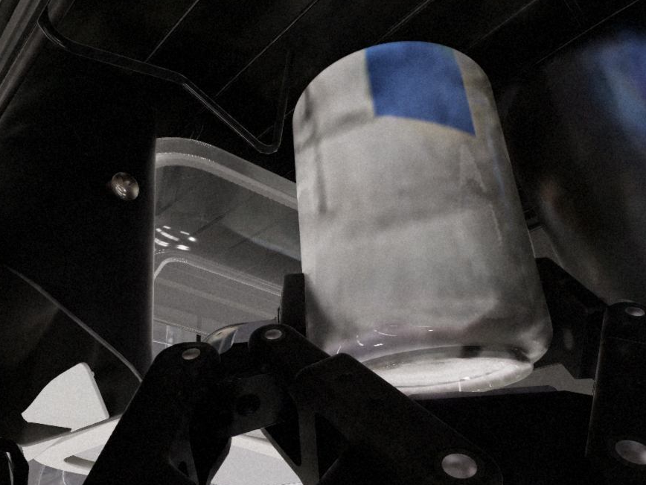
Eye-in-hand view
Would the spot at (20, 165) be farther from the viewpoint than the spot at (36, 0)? Yep
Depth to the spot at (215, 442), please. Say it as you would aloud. One hundred fifteen millimetres
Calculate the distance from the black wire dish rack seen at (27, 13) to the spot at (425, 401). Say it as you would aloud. Ninety millimetres
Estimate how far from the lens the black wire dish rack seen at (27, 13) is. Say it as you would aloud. Seventy millimetres
